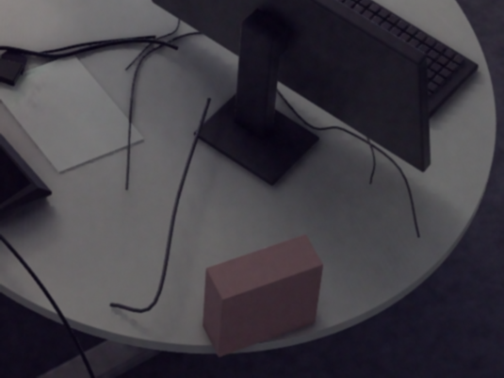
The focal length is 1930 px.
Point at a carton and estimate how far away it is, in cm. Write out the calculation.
Pixel: (279, 287)
Endpoints: (203, 315), (322, 273)
Span in the image = sqrt((322 - 203)**2 + (315 - 273)**2) = 126 px
Physical span ~ 18.7 cm
Depth = focal length * physical span / span in the image = 1930 * 18.7 / 126 = 286.4 cm
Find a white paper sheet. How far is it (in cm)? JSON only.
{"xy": [70, 111], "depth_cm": 306.9}
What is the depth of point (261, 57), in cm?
292.0
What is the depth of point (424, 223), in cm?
300.1
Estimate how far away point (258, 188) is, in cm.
301.4
